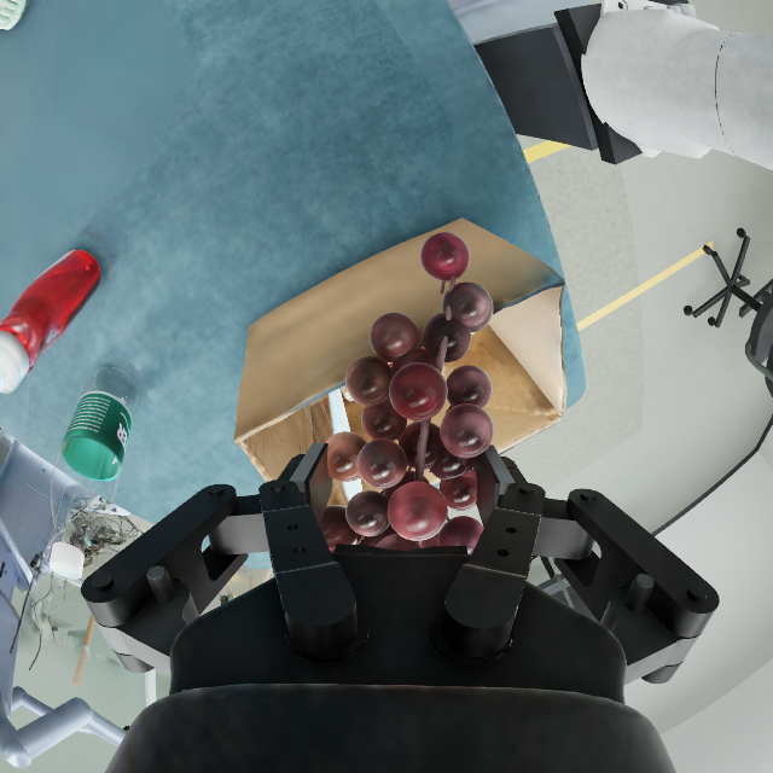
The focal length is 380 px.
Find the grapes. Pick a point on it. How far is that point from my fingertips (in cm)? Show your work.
Where the fingertips would meet: pixel (402, 469), depth ≈ 15.0 cm
Grapes: pixel (396, 527), depth ≈ 11.4 cm
Forward = object depth - fingertip depth = 11.4 - 15.0 = -3.6 cm
Right of the fingertips ≈ -0.3 cm
Down from the fingertips ≈ 1.1 cm
Straight-line distance = √(forward² + right² + down²) = √((-3.6)² + (-0.3)² + 1.1²) = 3.8 cm
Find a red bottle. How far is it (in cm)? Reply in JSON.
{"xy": [39, 315], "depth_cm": 18.9}
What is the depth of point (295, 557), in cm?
6.9
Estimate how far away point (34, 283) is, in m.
0.20
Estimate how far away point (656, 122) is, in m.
0.21
